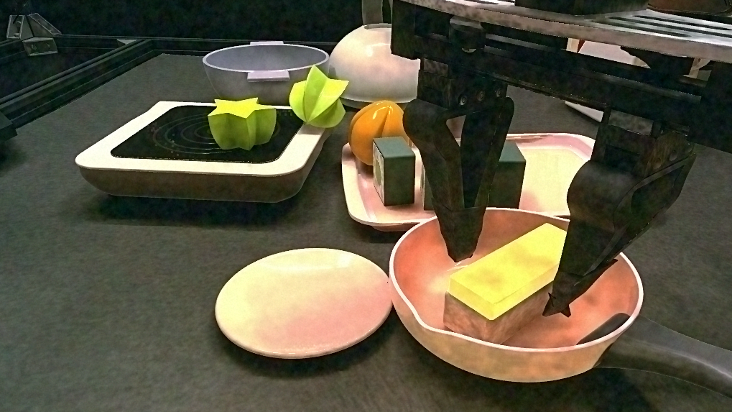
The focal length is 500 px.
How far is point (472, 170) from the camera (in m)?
0.245
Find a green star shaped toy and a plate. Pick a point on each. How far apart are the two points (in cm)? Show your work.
Green star shaped toy: at (249, 131), depth ≈ 32.2 cm
Plate: at (323, 318), depth ≈ 24.6 cm
Difference in the image plane ≈ 12.9 cm
Depth difference = 32.2 - 24.6 = 7.6 cm
Straight-line distance = √(difference in the image plane² + depth difference²) = √(12.9² + 7.6²) = 15.0 cm
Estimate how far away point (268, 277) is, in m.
0.270
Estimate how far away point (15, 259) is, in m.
0.289
